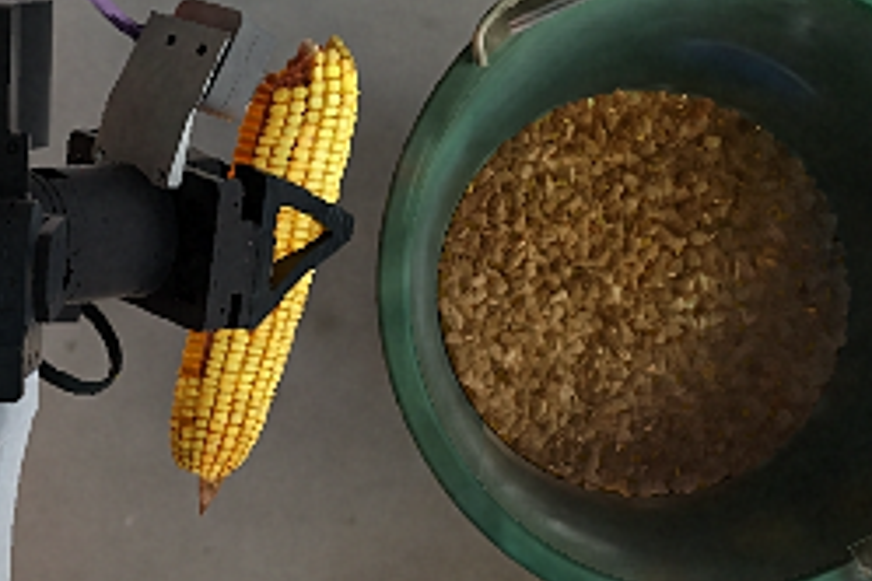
Would you mind estimating how wide the loose corn kernels seen at (663, 246) is in inches?
=> approximately 9.0 inches
Camera distance of the loose corn kernels seen at (663, 246) in inches?
=> approximately 51.2 inches
Measure the straight-line distance from the partly shelled corn cob seen at (222, 355) to the loose corn kernels seen at (663, 246). Measure in inches.
=> approximately 15.1 inches
How far is the partly shelled corn cob seen at (222, 355) from me, looking through this camera in inches?
=> approximately 40.2 inches
